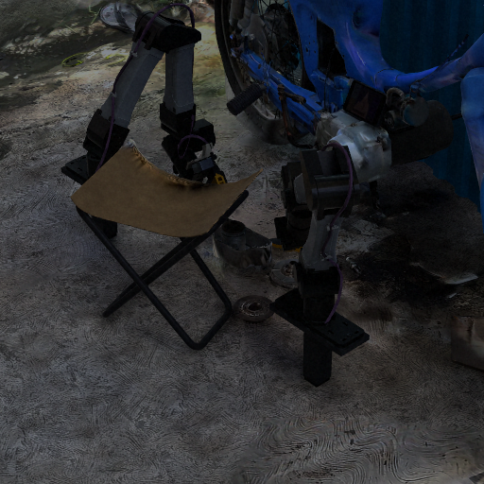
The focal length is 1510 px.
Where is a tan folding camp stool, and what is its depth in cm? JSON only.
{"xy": [129, 173], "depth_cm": 327.2}
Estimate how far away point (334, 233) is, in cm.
288.4
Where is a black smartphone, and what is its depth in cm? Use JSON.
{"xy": [371, 103], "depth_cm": 328.6}
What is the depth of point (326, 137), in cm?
337.2
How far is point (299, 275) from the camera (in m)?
3.010
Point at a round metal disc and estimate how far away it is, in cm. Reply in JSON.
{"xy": [254, 303], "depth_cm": 334.5}
